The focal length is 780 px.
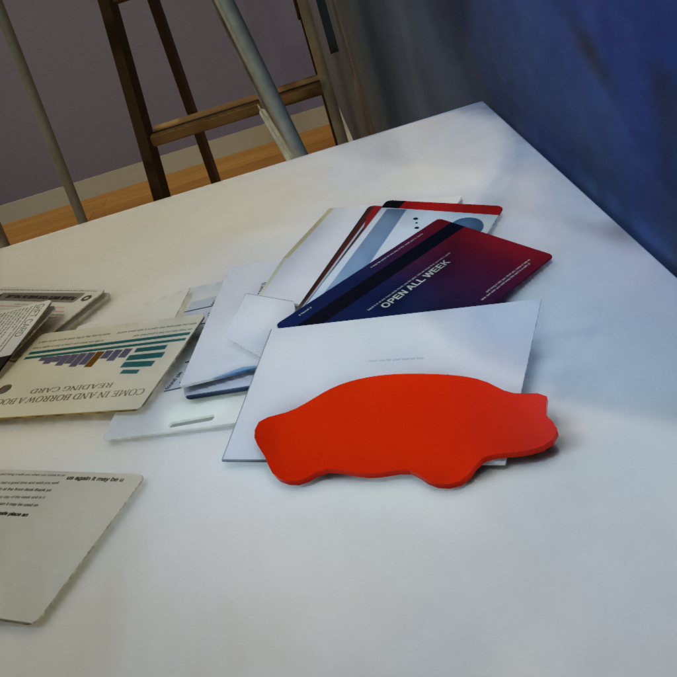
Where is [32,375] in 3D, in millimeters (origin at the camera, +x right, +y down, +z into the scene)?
(-124, 15, 313)

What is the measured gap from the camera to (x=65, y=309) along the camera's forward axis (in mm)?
366

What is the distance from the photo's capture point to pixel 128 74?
1.475 m

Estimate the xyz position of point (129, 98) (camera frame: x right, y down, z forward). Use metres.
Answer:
(-0.400, -0.460, 1.485)

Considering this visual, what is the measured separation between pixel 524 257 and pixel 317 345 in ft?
0.290

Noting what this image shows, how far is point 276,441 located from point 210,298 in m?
0.124

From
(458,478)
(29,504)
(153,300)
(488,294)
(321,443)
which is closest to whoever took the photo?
(458,478)

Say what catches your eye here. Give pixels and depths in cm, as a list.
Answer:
- cream reading card (41, 374): 31.2 cm

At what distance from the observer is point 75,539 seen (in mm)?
221

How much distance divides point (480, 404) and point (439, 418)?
0.012 m

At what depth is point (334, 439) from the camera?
0.723 feet

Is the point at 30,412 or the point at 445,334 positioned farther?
the point at 30,412

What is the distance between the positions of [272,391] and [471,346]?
6.4 centimetres

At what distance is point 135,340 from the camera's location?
31.0 centimetres

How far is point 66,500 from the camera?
0.239 metres

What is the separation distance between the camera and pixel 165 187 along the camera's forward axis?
5.170ft

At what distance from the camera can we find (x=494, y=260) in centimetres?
28.7
